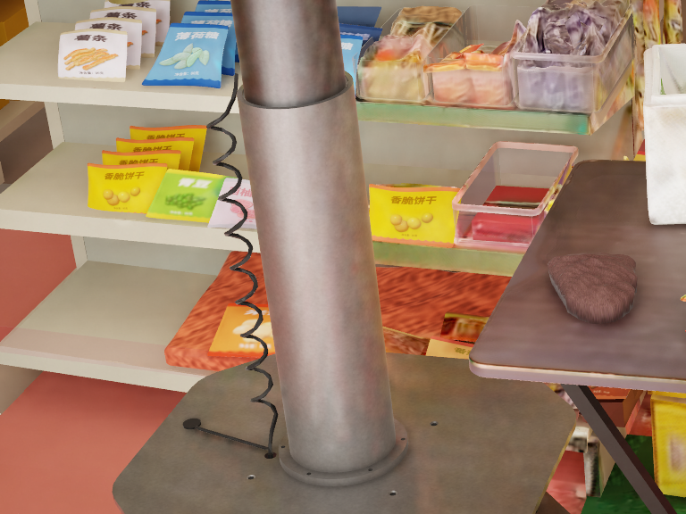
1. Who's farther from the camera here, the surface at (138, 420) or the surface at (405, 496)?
the surface at (138, 420)
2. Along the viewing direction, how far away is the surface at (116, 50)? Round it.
approx. 3.3 meters
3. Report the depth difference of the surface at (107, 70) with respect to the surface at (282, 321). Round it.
approx. 0.7 meters
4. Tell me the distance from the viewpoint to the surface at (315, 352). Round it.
approx. 2.6 meters
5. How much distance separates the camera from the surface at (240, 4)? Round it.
approx. 2.4 meters
